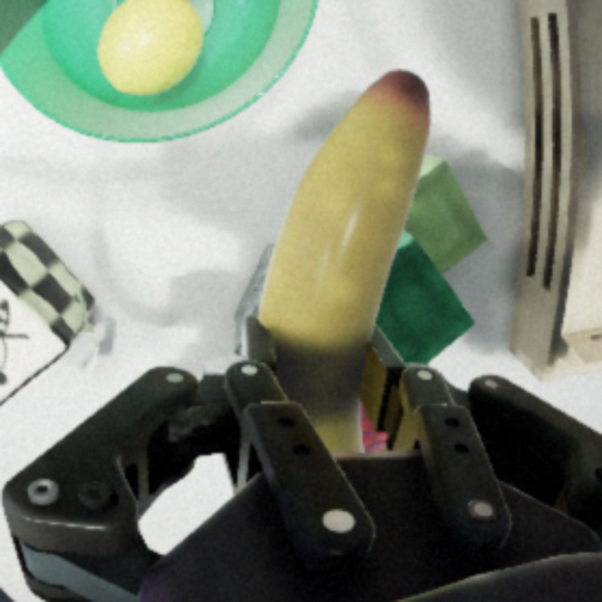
Is the spot at pixel (26, 214) at a shallower depth than the yellow banana at (352, 165)? no
By what amount is the spot at pixel (96, 387) deeper than the spot at pixel (549, 525) in inches? 9.8 inches
How far off is the spot at pixel (48, 443) from whoever took this picture in inches? 13.5 inches
Find the real distance, not the image one, between the spot at pixel (26, 214) and the yellow banana at (352, 165). I need it in inches. 9.3 inches
What's the z-distance of the spot at pixel (415, 216) from the camera in inches? 10.2 inches
